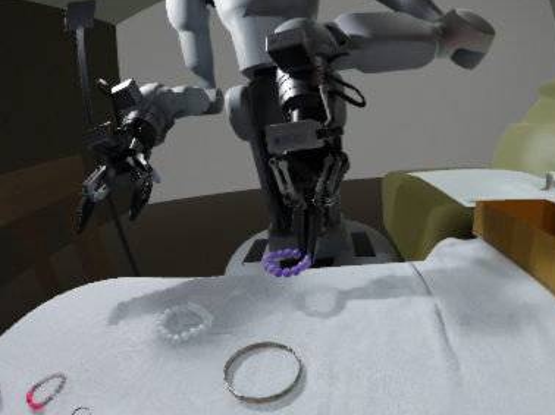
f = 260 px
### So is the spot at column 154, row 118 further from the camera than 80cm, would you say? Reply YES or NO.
NO

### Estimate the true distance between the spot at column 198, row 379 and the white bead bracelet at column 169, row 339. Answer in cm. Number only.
6.3

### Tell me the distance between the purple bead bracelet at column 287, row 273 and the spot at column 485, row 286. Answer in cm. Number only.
24.0

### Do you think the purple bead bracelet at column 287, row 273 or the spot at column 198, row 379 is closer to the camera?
spot at column 198, row 379

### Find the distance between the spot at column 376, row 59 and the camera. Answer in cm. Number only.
32.1

